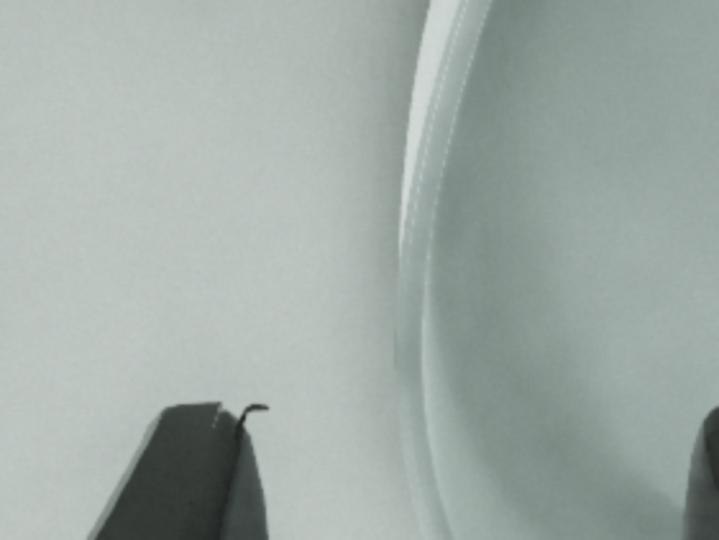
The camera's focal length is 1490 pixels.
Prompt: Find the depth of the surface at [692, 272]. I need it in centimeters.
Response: It's about 14.7 cm away.

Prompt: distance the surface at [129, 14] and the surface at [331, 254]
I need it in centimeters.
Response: 3.1 cm

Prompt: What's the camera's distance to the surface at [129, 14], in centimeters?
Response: 11.3 cm, roughly.

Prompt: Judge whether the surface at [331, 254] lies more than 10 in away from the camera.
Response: no

